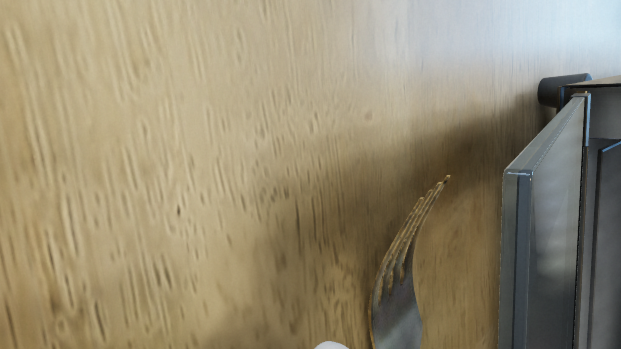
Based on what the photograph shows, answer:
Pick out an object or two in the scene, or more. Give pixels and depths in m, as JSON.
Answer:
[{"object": "fork", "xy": [393, 306], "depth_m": 0.197}]

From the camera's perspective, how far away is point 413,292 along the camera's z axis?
0.670 feet

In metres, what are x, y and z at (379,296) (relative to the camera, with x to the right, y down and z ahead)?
(0.022, 0.039, 0.189)

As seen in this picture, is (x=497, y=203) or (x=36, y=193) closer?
(x=36, y=193)

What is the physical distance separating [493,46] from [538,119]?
0.207 ft

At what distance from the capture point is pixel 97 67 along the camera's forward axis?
4.36 inches

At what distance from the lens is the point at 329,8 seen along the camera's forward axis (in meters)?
0.160

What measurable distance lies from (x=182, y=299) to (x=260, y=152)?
3.9cm

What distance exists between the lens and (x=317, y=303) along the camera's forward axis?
169 mm

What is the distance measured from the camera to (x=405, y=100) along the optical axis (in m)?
0.193

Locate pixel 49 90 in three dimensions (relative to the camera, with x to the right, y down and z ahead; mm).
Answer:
(-46, -15, 104)

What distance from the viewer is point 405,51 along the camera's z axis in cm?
19.0

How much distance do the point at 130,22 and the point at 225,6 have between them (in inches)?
0.98

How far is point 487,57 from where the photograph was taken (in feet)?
0.775

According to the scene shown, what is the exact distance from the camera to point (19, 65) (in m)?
0.100

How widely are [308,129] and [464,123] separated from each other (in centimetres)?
9.1

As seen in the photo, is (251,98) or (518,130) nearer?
(251,98)
